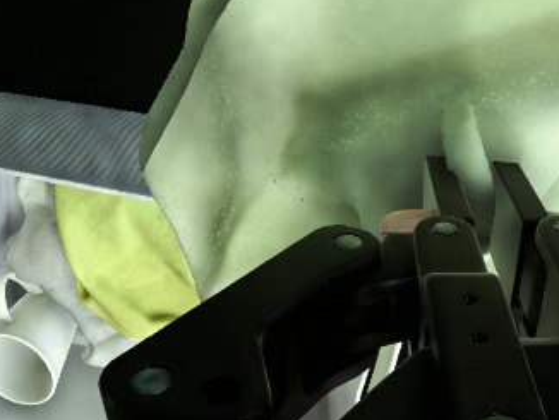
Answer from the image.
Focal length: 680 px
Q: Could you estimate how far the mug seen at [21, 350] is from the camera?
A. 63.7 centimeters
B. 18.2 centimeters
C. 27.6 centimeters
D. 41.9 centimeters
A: A. 63.7 centimeters
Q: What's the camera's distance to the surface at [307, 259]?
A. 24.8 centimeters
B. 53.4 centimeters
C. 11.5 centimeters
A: C. 11.5 centimeters
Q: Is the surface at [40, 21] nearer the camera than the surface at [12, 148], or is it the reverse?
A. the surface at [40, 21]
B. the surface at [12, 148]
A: B. the surface at [12, 148]
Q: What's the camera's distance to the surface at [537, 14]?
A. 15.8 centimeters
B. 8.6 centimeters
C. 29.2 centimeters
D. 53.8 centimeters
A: A. 15.8 centimeters
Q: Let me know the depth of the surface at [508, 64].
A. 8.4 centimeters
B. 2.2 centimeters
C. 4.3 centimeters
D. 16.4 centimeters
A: D. 16.4 centimeters
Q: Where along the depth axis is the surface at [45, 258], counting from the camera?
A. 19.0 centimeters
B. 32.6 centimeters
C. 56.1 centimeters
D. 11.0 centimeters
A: C. 56.1 centimeters
